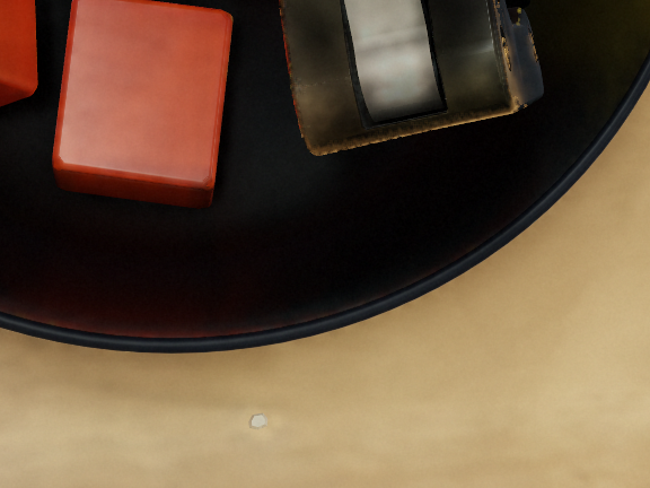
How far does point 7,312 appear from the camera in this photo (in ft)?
1.074

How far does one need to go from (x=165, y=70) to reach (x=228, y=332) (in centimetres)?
6.5

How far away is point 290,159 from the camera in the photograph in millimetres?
396

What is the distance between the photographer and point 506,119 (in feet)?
1.259

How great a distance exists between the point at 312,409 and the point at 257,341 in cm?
6.9

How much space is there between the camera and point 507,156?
37.5cm

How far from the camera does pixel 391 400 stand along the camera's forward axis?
39.4 centimetres

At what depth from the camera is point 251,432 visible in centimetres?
39.1

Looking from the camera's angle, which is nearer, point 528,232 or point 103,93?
point 103,93

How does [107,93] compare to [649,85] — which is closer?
[107,93]

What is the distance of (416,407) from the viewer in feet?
1.294

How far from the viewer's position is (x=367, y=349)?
0.396 metres

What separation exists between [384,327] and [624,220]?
4.9 centimetres

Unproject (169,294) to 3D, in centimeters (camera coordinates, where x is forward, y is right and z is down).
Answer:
(37.5, -2.7, 0.9)

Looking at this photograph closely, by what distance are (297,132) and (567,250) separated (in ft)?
0.178

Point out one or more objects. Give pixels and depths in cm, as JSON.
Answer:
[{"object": "red block", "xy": [147, 95], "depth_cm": 37.9}]

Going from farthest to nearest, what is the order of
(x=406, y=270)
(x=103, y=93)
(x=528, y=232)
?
(x=528, y=232)
(x=103, y=93)
(x=406, y=270)

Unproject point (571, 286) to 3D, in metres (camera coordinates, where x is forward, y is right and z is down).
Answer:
(0.401, 0.045, 0.008)
